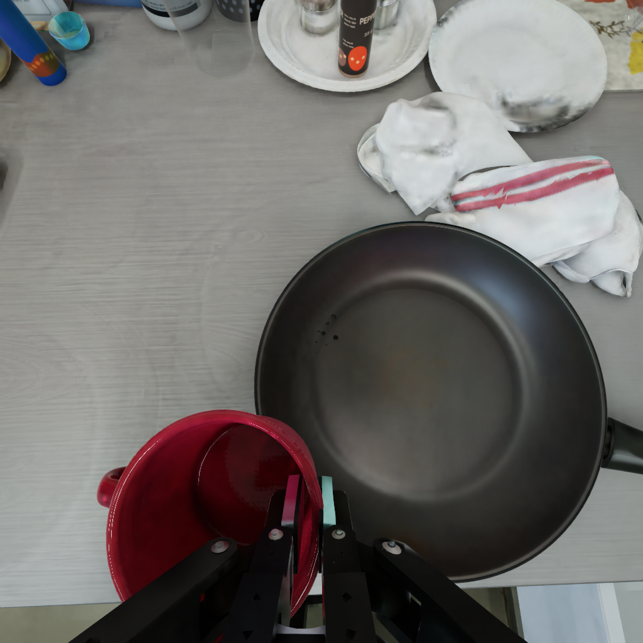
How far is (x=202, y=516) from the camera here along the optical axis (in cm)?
20.3

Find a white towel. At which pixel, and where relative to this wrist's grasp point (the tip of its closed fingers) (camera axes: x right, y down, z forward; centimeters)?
(463, 132), offset (16.0, -29.0, 19.6)

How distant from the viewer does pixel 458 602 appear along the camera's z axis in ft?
0.30

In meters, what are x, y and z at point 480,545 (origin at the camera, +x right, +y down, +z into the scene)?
(0.137, 0.192, 0.281)

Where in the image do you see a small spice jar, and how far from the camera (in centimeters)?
(351, 44), 38.9 centimeters

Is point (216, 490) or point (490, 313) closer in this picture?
point (216, 490)

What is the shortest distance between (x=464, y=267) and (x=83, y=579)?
1.595 ft

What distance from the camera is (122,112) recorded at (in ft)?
1.39

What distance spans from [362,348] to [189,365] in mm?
187

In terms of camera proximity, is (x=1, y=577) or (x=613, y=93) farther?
(x=613, y=93)

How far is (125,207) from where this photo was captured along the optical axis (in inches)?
15.52

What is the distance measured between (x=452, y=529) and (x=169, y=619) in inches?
11.21

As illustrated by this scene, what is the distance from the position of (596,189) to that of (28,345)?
1.988 feet

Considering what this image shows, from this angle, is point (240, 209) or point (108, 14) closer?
point (240, 209)

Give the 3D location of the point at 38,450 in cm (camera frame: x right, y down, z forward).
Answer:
(-28.9, 13.2, 33.5)

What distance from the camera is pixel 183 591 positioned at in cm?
9.5

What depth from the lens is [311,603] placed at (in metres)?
1.04

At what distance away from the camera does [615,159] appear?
406mm

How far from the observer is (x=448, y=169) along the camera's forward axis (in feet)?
1.16
